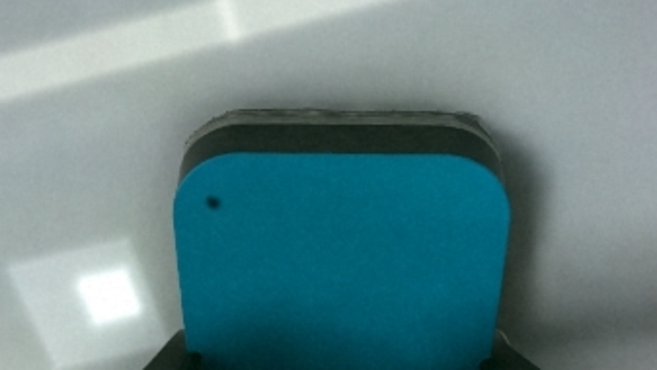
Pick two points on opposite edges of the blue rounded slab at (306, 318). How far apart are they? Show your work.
Real span ≈ 4.8 cm
Opposite edges: (183, 318), (496, 318)
Apparent span = 496 − 183 = 313 px
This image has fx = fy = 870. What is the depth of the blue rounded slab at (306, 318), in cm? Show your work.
Depth = focal length × real span ÷ apparent span = 870 × 4.8 ÷ 313 = 13.3 cm
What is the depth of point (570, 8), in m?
0.131
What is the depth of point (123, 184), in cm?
14.5
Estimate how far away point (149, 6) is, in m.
0.132
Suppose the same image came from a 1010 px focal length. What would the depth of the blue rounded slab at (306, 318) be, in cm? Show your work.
Depth = focal length × real span ÷ apparent span = 1010 × 4.8 ÷ 313 = 15.5 cm
